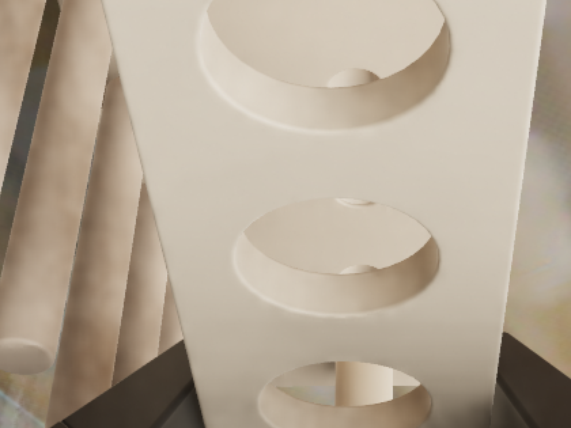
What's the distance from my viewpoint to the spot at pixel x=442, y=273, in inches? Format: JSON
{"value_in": 4.8}

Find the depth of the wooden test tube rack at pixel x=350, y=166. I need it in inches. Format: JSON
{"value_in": 4.3}

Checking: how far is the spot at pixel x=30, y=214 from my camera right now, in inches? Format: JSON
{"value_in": 6.2}

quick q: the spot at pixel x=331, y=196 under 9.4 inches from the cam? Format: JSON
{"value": true}

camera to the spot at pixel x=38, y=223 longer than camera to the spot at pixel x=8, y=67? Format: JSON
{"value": true}

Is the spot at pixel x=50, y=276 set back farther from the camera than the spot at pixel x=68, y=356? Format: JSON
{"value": false}

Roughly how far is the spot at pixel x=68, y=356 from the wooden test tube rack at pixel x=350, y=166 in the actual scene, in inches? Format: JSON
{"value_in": 3.3}

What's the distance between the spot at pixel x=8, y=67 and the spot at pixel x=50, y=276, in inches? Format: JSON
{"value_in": 1.2}

